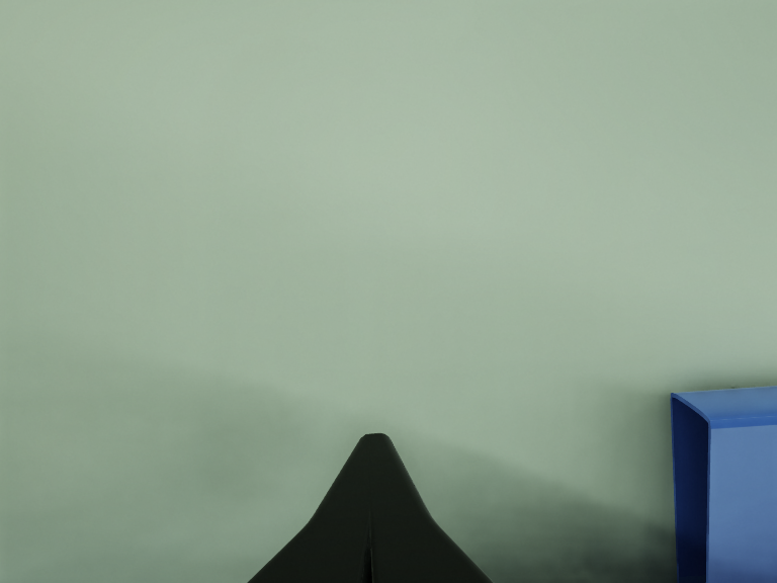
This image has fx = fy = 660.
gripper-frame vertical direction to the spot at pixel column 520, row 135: up
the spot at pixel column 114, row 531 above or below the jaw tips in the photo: below
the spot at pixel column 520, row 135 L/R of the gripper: right
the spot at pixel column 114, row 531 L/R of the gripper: left
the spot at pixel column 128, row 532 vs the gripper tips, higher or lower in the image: lower
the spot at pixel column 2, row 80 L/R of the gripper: left
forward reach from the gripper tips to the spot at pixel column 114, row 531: 0.9 cm
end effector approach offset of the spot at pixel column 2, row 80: 4.4 cm
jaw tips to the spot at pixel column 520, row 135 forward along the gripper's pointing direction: 3.8 cm
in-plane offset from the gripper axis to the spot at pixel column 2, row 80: left: 7.2 cm; up: 5.7 cm
